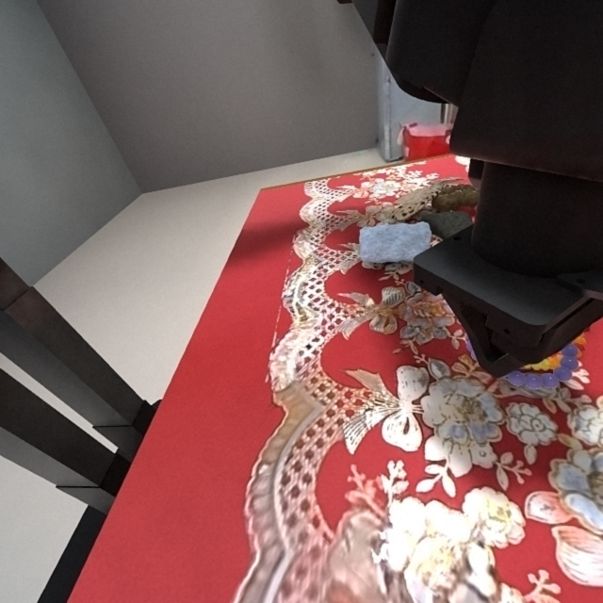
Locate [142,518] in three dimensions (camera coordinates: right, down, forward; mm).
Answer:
(-110, 150, 213)

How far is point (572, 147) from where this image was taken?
91 mm

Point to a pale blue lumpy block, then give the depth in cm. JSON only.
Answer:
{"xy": [402, 236], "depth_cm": 34.1}

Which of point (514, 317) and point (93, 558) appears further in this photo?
point (93, 558)

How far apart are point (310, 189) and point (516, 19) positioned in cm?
54.5

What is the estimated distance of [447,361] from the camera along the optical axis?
10.11 inches

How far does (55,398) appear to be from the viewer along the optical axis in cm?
146.2

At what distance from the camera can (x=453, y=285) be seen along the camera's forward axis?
0.140 metres

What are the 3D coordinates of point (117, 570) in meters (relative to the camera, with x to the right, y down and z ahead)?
(-0.115, 0.168, 0.193)

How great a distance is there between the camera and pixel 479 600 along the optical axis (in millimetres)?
152

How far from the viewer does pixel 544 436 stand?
0.656 ft

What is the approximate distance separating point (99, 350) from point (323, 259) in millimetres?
1717

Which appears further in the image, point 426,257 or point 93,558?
point 93,558

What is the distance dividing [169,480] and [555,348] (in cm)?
25.6

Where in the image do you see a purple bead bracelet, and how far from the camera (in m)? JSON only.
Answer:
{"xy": [566, 375], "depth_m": 0.195}

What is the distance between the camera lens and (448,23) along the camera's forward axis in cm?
11.2

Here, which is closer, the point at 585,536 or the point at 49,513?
the point at 585,536

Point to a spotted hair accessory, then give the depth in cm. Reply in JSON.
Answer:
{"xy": [455, 197], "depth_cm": 41.5}

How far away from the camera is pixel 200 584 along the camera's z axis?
179 millimetres

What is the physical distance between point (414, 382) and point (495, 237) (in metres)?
0.146
